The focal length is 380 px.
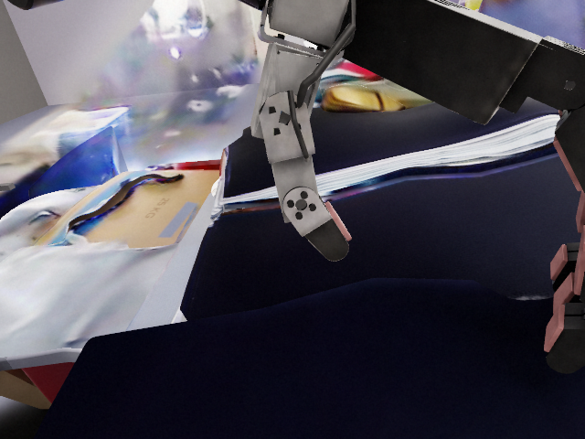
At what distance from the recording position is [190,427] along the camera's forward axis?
230mm

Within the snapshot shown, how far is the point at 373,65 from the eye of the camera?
0.632 ft

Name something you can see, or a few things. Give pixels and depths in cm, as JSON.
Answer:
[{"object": "tan sheet", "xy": [165, 215], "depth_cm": 91.3}]

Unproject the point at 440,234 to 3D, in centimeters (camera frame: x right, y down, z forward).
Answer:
(14.3, 1.5, 37.0)

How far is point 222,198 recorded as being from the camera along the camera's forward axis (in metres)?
0.504

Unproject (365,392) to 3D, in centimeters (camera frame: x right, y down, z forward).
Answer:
(4.5, 10.7, 23.5)

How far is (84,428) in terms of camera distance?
237 millimetres

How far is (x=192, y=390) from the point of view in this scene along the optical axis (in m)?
0.250

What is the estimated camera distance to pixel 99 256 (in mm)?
770

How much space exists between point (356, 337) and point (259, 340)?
7.0 cm

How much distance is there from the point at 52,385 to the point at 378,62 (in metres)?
0.820

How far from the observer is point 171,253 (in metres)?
0.742

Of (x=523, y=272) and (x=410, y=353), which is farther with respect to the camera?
(x=523, y=272)

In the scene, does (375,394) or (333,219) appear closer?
(333,219)

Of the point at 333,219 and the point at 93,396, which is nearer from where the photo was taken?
the point at 333,219

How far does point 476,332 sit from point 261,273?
18.2cm

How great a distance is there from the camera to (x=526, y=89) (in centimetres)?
16.8

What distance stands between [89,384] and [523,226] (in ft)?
1.280
